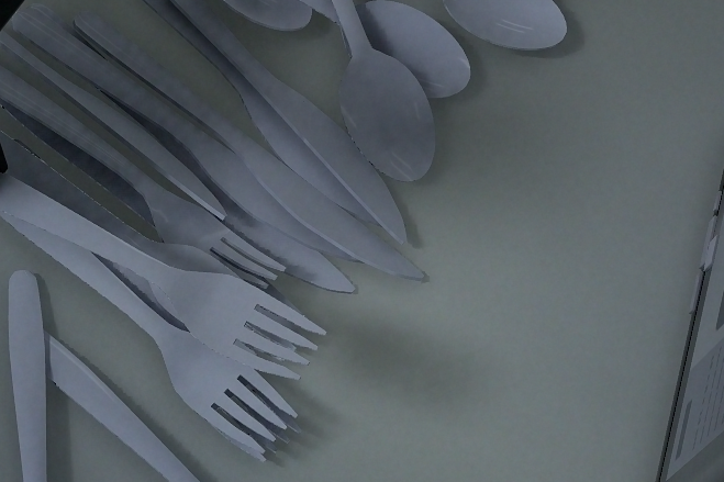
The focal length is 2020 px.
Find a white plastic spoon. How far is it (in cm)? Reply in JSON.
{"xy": [383, 125], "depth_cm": 73.1}
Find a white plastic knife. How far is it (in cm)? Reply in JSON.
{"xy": [156, 160], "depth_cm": 69.7}
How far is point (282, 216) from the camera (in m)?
0.708
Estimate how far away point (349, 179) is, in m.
0.715
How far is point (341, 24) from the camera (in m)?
0.733
